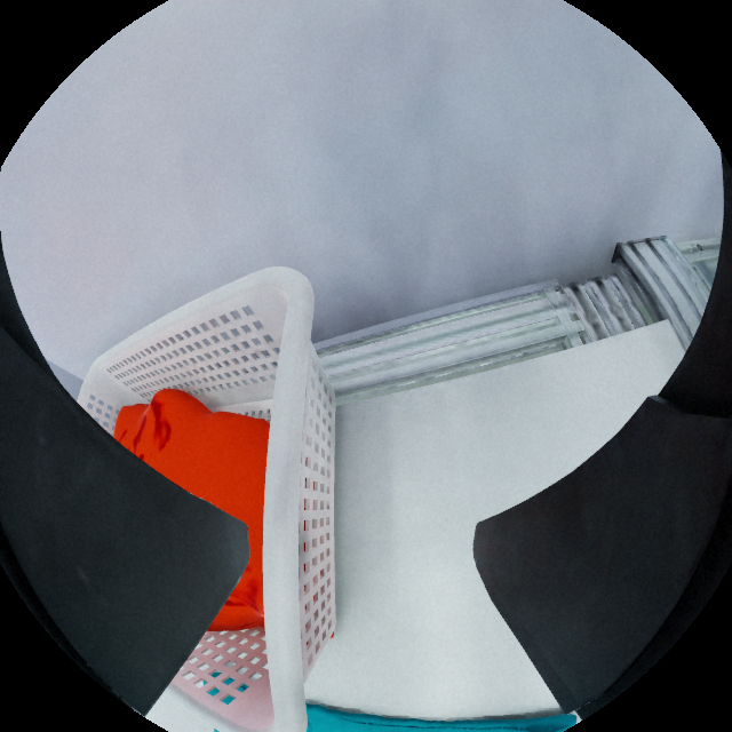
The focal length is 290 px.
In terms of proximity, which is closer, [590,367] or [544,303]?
[590,367]

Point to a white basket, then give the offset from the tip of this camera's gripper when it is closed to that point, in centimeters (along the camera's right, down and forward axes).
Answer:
[285,557], offset (-2.5, 2.3, 1.1)

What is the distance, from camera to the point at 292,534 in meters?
0.083

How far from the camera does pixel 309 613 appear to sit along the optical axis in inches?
4.04

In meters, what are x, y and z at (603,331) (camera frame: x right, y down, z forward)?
(0.196, -0.029, 0.178)

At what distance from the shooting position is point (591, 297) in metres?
0.201

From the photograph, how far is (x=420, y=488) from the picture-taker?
17.3 centimetres

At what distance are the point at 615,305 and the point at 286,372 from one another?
0.267 meters

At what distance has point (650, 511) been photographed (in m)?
0.018

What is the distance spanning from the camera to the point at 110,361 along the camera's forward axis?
0.732ft

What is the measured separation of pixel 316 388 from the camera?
16.5cm

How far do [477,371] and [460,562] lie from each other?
15.1cm

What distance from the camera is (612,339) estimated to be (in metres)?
0.162

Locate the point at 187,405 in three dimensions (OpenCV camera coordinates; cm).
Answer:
(-16.4, 3.6, 22.6)

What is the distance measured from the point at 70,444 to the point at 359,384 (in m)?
0.221

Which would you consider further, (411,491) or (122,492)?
(411,491)

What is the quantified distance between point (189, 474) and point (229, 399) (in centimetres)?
9.4

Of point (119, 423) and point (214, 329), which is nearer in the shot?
point (214, 329)
